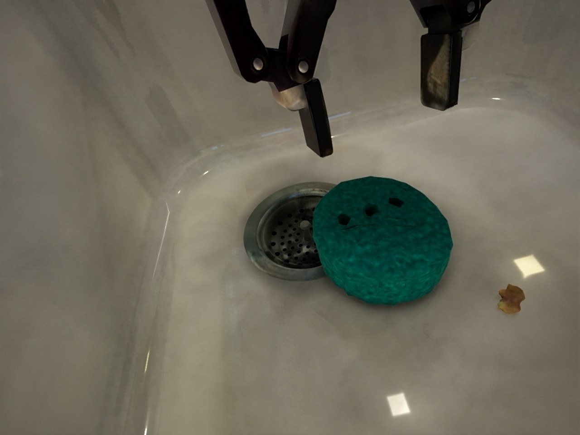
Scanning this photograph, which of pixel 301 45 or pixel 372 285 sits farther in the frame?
pixel 372 285

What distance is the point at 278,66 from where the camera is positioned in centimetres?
12.0

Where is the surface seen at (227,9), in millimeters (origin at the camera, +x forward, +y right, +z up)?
(101, -23, 75)

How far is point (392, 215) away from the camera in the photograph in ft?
0.64

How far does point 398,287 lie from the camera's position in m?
0.18

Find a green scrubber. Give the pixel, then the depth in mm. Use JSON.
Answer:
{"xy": [386, 251], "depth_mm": 174}

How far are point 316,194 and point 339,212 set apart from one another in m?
0.08

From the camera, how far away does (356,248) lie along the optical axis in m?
0.18

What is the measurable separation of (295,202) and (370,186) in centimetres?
8.9

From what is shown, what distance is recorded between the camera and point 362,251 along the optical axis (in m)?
0.18

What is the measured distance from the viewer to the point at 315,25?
0.366ft

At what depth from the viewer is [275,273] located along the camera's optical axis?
0.756 ft

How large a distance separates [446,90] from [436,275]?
108 millimetres

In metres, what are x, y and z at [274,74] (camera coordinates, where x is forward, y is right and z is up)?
(0.121, -0.007, 0.062)

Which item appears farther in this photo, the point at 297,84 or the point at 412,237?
the point at 412,237

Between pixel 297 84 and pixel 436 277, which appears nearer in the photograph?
pixel 297 84

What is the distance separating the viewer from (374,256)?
0.17 m

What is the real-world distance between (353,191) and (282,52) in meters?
0.12
